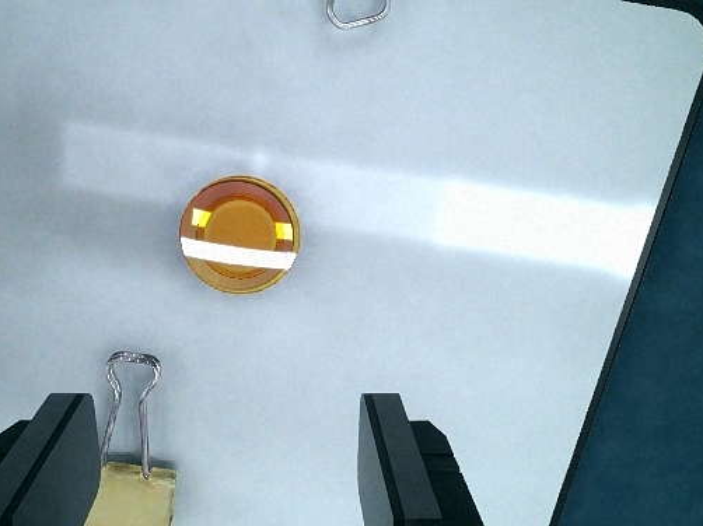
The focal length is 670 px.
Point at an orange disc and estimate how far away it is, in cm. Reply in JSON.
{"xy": [237, 211], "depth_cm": 16.4}
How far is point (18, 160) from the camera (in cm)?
17.4
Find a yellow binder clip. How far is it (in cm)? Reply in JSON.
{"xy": [137, 500], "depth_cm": 19.7}
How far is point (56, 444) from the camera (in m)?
0.106
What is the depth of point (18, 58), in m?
0.166
